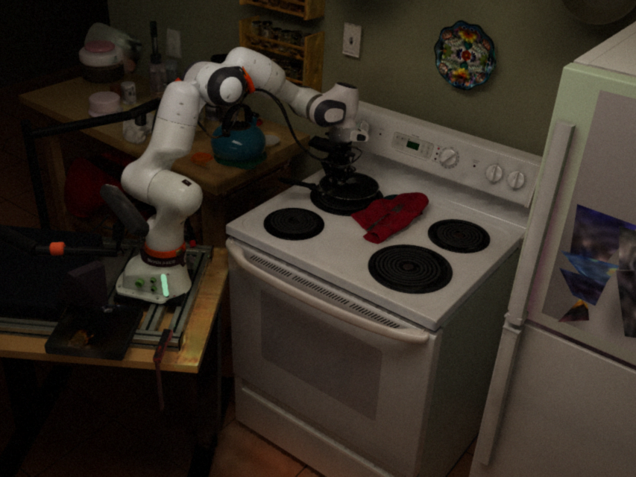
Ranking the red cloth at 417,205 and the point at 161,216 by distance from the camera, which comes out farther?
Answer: the red cloth at 417,205
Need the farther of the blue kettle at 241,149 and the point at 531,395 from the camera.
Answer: the blue kettle at 241,149
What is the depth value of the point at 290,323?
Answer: 2.30 metres
